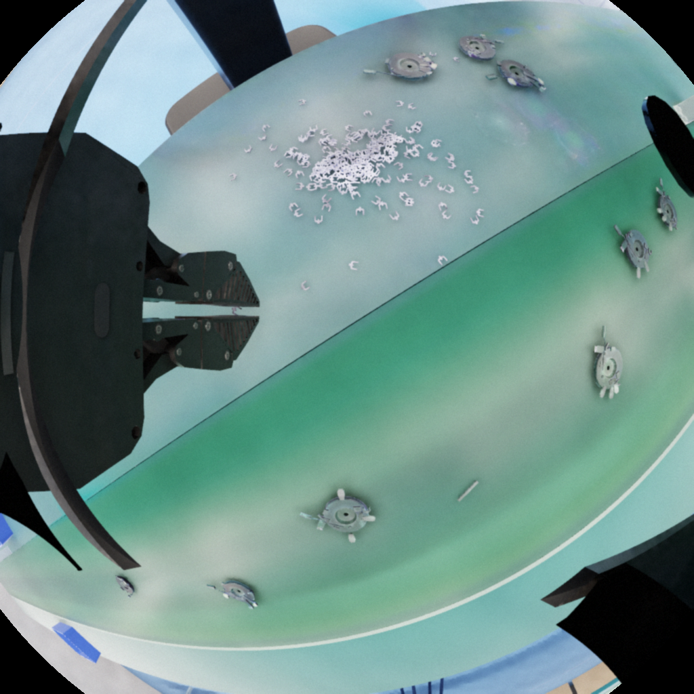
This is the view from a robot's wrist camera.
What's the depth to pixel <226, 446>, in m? 0.255 metres
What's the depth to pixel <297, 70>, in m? 0.207 metres
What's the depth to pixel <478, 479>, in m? 0.240 metres
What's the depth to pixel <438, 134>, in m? 0.207 metres
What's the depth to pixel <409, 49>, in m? 0.195 metres
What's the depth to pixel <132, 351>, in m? 0.067 metres
